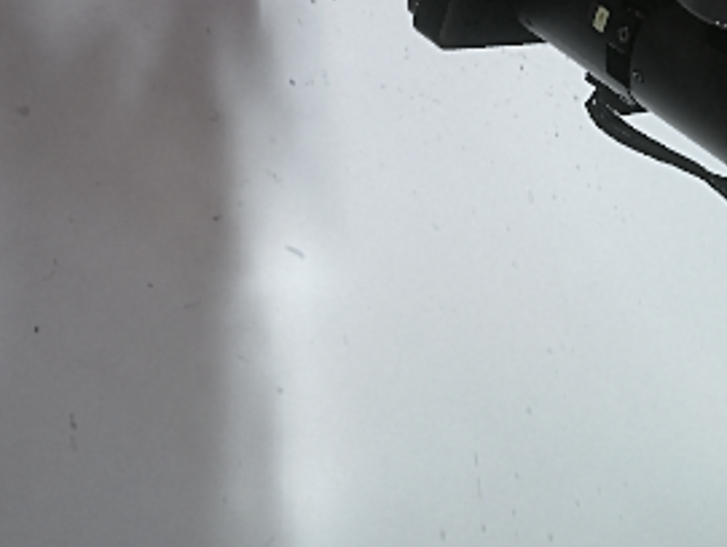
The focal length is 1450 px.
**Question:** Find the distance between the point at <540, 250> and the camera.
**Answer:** 59.5 centimeters.

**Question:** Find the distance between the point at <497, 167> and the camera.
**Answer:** 59.5 centimeters.

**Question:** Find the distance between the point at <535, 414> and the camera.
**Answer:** 56.7 centimeters.

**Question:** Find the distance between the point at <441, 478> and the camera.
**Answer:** 53.2 centimeters.

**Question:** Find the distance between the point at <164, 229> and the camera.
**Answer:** 49.5 centimeters.

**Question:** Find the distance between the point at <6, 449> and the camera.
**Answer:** 44.3 centimeters.

